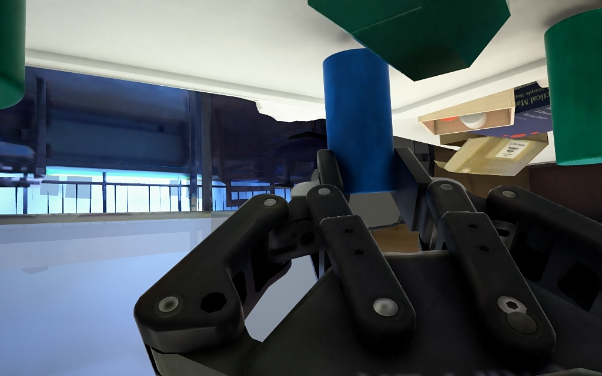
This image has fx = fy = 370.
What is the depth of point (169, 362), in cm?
8.2
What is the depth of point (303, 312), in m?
0.082
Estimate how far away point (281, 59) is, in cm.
19.3
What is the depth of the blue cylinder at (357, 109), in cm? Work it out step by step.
Actual size ≈ 6.0 cm
Edges: (354, 48), (363, 193)
Apparent size = √((363 - 354)² + (193 - 48)²) = 145 px
Depth = focal length × actual size / apparent size = 370 × 6.0 / 145 = 15.3 cm
